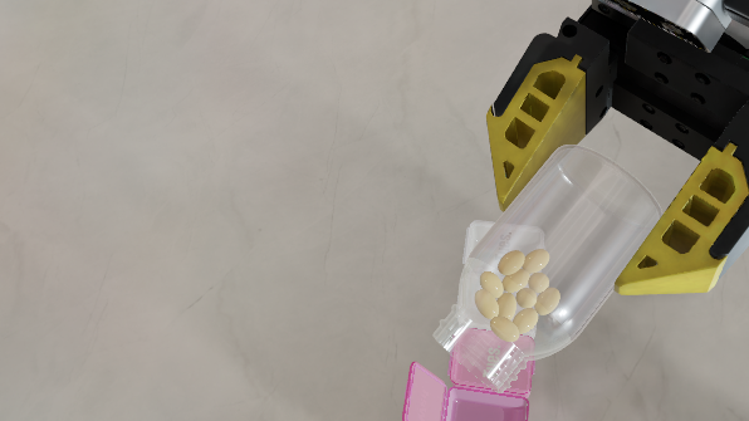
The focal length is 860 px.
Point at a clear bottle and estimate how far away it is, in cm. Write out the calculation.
Pixel: (504, 279)
Opposite edges: (463, 366), (626, 171)
Size in the image = sqrt((626 - 463)^2 + (366 - 171)^2) = 254 px
True size ≈ 9.3 cm
Depth = focal length * true size / size in the image = 860 * 9.3 / 254 = 31.5 cm
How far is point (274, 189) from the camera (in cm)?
50.7
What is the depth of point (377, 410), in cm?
43.4
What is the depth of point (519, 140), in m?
0.36
